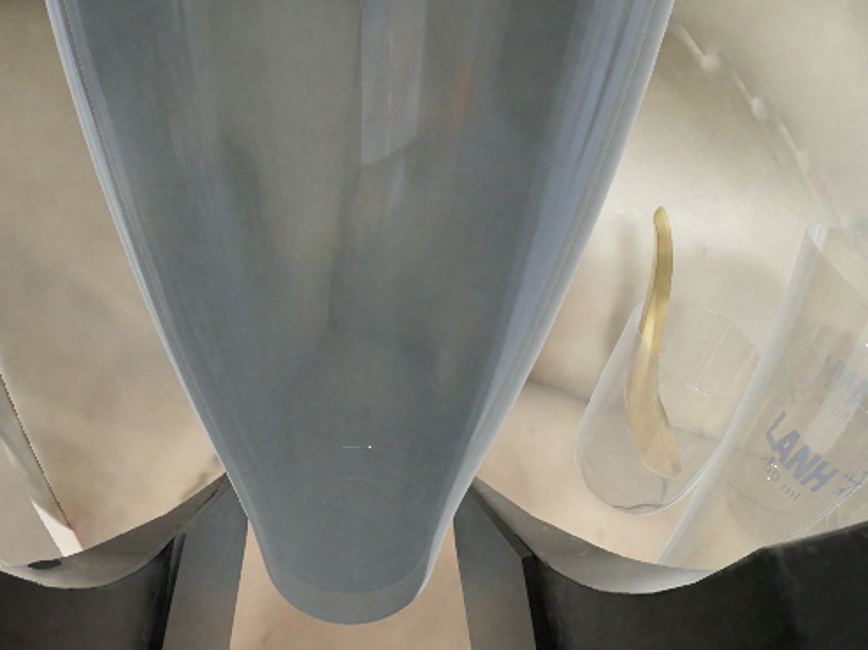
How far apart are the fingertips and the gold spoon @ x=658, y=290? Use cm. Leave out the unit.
14.4
